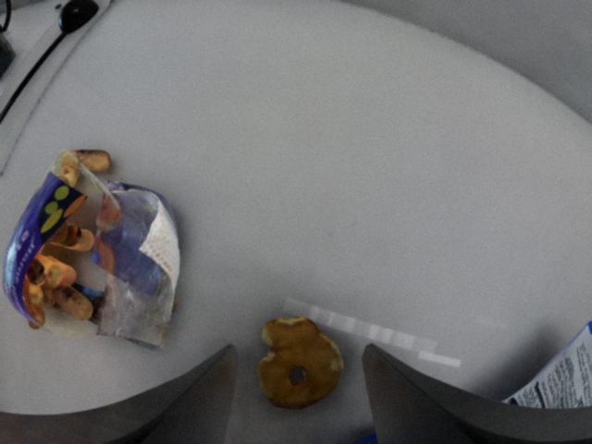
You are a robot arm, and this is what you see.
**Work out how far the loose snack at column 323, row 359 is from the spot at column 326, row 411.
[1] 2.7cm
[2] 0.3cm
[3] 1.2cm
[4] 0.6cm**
1

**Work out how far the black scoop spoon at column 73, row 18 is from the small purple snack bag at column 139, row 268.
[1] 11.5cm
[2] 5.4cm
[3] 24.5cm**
3

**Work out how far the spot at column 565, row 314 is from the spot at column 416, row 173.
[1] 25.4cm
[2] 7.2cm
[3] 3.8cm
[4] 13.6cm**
4

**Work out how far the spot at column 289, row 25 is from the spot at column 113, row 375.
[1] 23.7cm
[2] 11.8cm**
1

